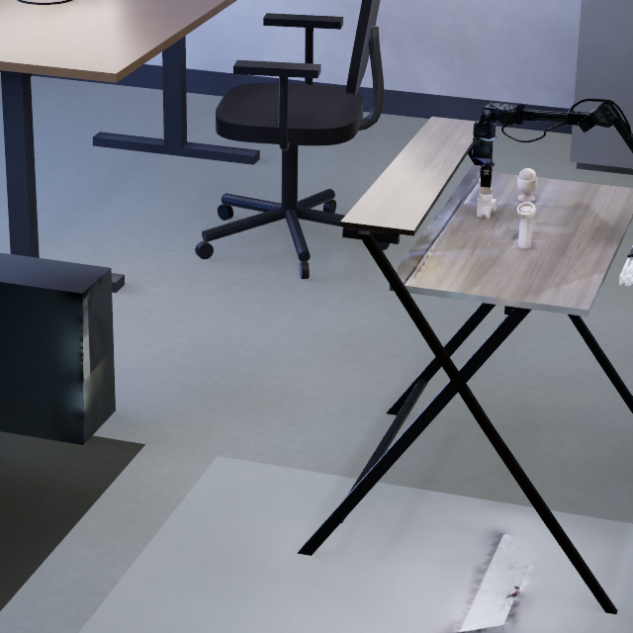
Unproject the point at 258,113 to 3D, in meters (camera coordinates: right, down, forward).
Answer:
(-0.185, -0.648, 6.018)

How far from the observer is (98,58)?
5662 millimetres

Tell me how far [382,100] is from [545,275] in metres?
1.994

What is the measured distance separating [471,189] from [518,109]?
36.6 centimetres

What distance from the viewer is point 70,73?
18.263ft

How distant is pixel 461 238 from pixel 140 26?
2019 mm

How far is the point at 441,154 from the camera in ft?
14.810

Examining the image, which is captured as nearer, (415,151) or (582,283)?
(582,283)

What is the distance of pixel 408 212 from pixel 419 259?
134mm

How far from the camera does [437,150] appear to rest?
4.541m

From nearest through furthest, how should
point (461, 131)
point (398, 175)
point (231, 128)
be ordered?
1. point (398, 175)
2. point (461, 131)
3. point (231, 128)

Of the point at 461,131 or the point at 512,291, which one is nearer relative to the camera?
the point at 512,291

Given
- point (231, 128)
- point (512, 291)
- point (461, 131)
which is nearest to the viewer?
point (512, 291)

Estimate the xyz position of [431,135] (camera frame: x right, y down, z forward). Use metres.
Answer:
(0.284, -0.445, 4.645)

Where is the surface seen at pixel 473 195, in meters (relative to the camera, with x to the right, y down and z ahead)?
(0.385, -0.298, 4.636)

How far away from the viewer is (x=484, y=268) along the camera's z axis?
165.30 inches

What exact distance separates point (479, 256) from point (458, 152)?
0.371m

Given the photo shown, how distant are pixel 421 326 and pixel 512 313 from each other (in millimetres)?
202

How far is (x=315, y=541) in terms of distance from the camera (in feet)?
14.522

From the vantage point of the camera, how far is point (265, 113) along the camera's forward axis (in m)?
6.019

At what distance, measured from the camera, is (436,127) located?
4.711 meters

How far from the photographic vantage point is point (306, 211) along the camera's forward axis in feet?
20.432

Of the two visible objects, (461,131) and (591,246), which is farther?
(461,131)
